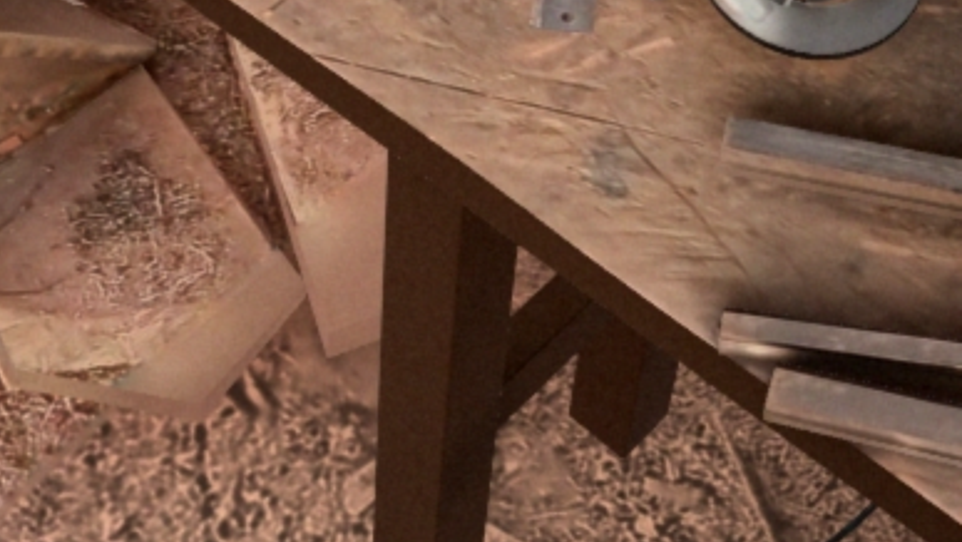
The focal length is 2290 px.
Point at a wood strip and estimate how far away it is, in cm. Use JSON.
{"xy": [916, 356], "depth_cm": 128.6}
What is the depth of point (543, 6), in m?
1.48
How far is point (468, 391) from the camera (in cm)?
173.5
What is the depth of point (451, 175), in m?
1.44
